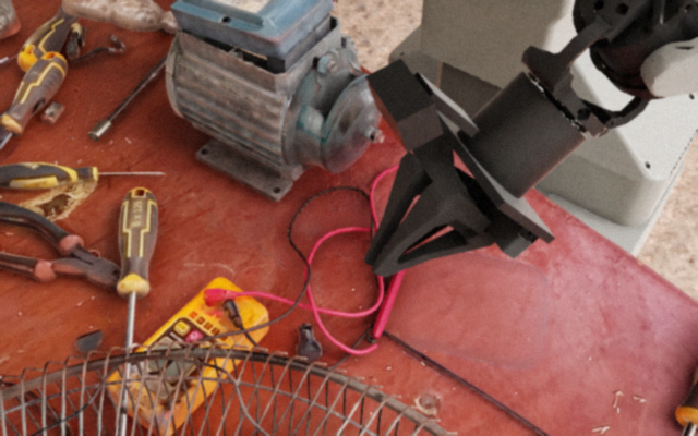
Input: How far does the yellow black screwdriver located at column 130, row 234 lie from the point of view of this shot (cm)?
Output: 54.9cm
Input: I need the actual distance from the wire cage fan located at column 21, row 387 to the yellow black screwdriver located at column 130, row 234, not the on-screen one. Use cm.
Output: 17.1cm
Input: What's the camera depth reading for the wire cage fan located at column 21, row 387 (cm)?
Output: 39.6cm
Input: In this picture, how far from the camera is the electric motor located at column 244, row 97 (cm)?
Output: 54.4cm
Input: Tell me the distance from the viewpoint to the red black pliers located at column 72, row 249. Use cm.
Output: 56.3cm
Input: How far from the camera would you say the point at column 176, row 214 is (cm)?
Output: 60.0cm
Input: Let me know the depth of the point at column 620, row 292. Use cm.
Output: 55.6cm
